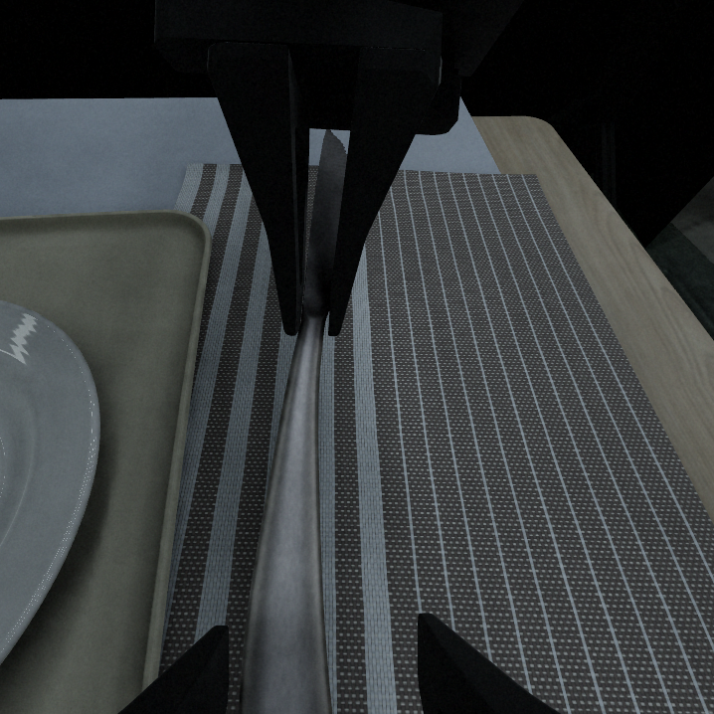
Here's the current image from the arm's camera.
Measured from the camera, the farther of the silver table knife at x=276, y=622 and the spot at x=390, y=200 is the spot at x=390, y=200.
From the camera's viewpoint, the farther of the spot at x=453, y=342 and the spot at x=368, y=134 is the spot at x=453, y=342.
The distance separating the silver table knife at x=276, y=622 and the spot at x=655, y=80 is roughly 170.4 cm.
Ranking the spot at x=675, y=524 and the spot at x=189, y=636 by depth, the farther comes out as the spot at x=675, y=524.
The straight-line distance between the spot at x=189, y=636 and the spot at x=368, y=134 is 19.6 cm.
